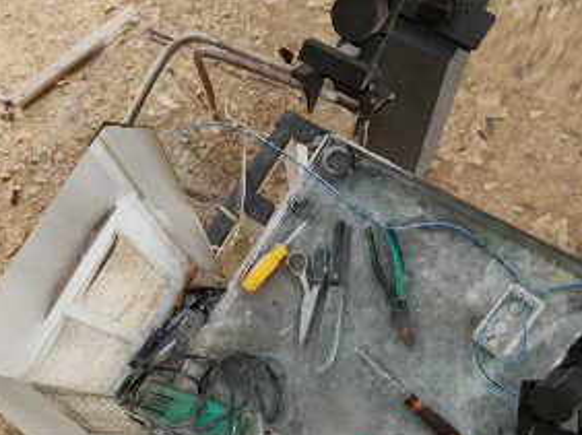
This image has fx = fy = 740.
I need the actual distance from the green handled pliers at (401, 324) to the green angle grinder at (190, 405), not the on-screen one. about 38 cm
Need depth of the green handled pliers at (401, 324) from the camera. about 126 cm
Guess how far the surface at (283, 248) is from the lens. about 130 cm
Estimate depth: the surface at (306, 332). about 127 cm
